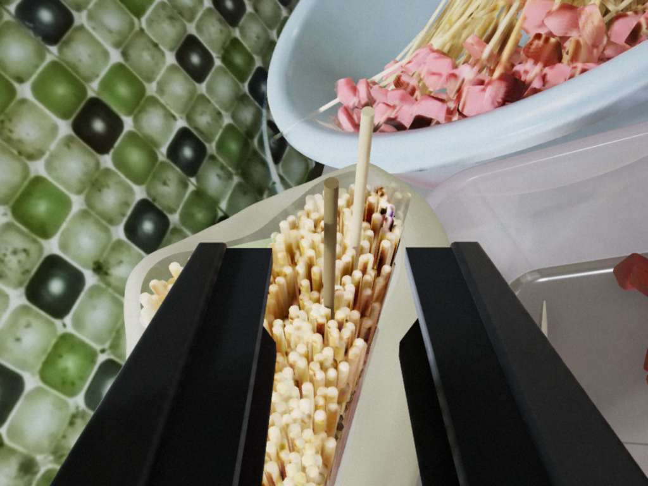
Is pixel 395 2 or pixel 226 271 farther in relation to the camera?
pixel 395 2

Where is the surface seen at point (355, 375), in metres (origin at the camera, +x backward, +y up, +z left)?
(-0.157, -0.033, -0.008)

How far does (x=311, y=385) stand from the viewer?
0.443 ft

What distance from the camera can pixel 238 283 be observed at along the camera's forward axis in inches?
3.61

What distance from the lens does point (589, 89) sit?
23.0cm

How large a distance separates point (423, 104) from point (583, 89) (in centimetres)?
7.2

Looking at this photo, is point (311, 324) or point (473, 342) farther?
point (311, 324)

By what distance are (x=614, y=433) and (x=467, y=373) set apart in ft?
0.054

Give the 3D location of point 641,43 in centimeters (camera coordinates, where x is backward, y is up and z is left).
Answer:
(-22.8, 7.2, -11.5)

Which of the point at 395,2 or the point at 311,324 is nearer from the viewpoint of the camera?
the point at 311,324

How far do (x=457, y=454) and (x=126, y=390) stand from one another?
0.117 feet

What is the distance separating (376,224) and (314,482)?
0.221 ft

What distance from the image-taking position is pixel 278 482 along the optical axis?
13.6 cm

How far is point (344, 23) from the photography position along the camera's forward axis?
18.72 inches

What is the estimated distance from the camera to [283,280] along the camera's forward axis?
151mm

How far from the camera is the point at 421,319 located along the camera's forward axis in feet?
0.282

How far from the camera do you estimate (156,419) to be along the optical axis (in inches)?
2.53
